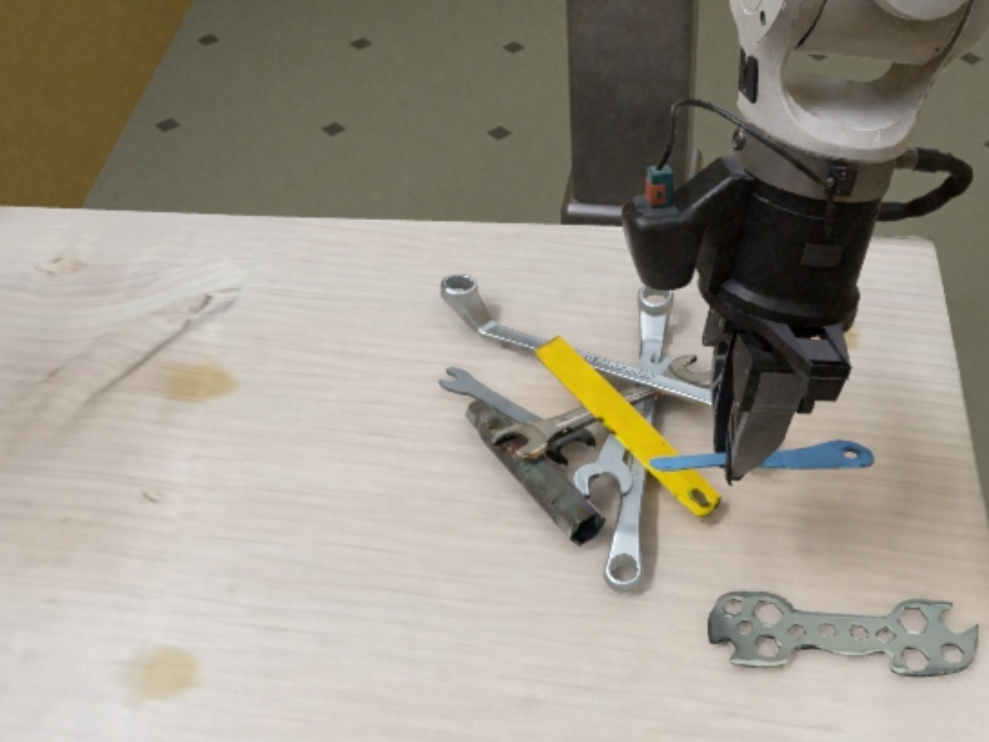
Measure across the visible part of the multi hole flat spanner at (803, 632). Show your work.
Real span ≈ 14.4 cm
Opposite edges: (708, 628), (977, 640)
Span in pixels = √((977 - 708)² + (640 - 628)²) = 269 px
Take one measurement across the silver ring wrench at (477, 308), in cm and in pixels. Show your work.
Real span ≈ 7.7 cm
Opposite edges: (442, 279), (529, 351)
Span in pixels = √((529 - 442)² + (351 - 279)²) = 113 px
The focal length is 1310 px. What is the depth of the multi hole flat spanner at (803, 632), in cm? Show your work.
Distance = focal length · real span / span in pixels = 1310 · 14.4 / 269 = 70.1 cm
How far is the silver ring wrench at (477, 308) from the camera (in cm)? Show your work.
Distance = focal length · real span / span in pixels = 1310 · 7.7 / 113 = 89.3 cm
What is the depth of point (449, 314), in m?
0.879
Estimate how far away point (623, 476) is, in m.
0.755
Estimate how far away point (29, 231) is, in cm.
93.2
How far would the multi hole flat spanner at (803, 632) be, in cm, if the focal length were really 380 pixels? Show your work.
Distance = focal length · real span / span in pixels = 380 · 14.4 / 269 = 20.3 cm
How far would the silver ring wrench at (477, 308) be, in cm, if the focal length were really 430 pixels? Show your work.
Distance = focal length · real span / span in pixels = 430 · 7.7 / 113 = 29.3 cm
